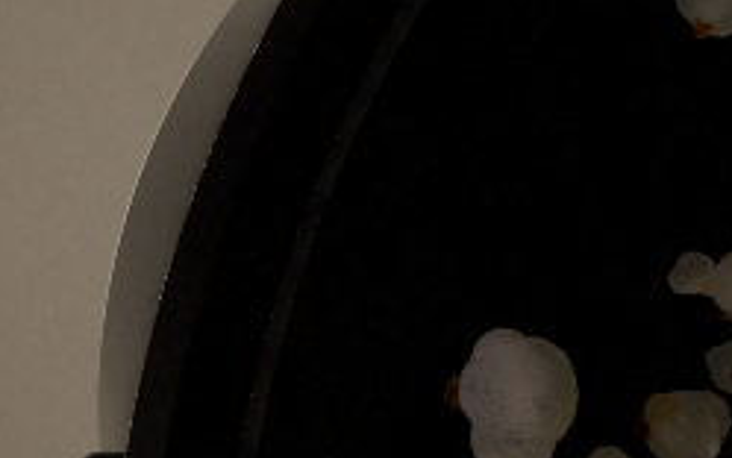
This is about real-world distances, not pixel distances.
line length the spot at pixel <271, 268> to the spot at pixel <374, 48>:
1.9 cm
distance from camera to the spot at pixel <271, 268>:
10.0 cm
the spot at pixel <216, 412> depth (from camera):
10.0 cm
the spot at pixel <474, 330> range from camera:
19.4 cm
the spot at pixel <592, 444> z-depth:
21.9 cm
the spot at pixel <318, 309> camera range:
17.3 cm
proximity winner the spot at pixel <465, 306> vs the spot at pixel <374, 48>:
The spot at pixel <374, 48>
